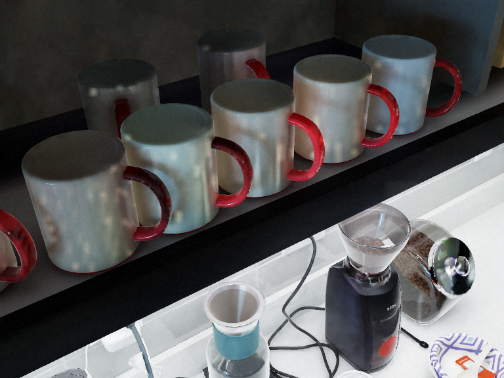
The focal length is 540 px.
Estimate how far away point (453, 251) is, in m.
1.175
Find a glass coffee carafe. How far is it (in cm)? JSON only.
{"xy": [249, 361], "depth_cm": 102.0}
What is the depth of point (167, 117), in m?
0.487
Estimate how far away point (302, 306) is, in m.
1.254
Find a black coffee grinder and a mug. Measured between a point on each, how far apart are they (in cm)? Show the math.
Black coffee grinder: at (367, 285), depth ≈ 104.8 cm
Mug: at (242, 121), depth ≈ 49.3 cm
Gap across the image ≈ 33.9 cm
Depth gap = 104.8 - 49.3 = 55.5 cm
Total distance = sqrt(gap across the image^2 + depth gap^2) = sqrt(33.9^2 + 55.5^2) = 65.0 cm
